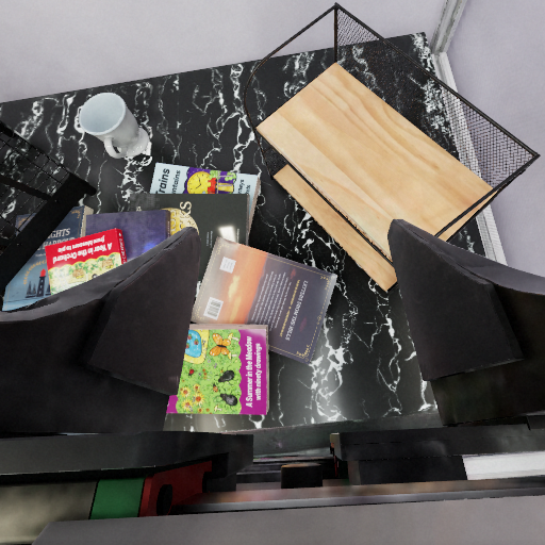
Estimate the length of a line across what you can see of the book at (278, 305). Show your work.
Actual span ~ 20.8 cm
Endpoints: (202, 281), (323, 320)
Span in the image = sqrt((323 - 202)**2 + (320 - 281)**2) = 127 px
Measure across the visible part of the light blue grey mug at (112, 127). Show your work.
Actual span ~ 7.4 cm
Endpoints: (98, 138), (132, 113)
Span in the image = sqrt((132 - 98)**2 + (138 - 113)**2) = 42 px
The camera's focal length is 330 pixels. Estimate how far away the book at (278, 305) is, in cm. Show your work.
Distance from the camera = focal length * actual span / span in the image = 330 * 20.8 / 127 = 54.0 cm
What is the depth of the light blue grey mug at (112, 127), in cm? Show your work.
Distance from the camera = focal length * actual span / span in the image = 330 * 7.4 / 42 = 58.1 cm
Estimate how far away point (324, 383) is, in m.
0.515
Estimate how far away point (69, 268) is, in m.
0.549
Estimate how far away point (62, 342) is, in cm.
6.7
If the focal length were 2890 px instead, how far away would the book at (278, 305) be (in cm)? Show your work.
Distance from the camera = focal length * actual span / span in the image = 2890 * 20.8 / 127 = 473.3 cm
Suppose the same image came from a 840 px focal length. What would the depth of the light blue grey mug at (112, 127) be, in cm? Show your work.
Distance from the camera = focal length * actual span / span in the image = 840 * 7.4 / 42 = 148.0 cm
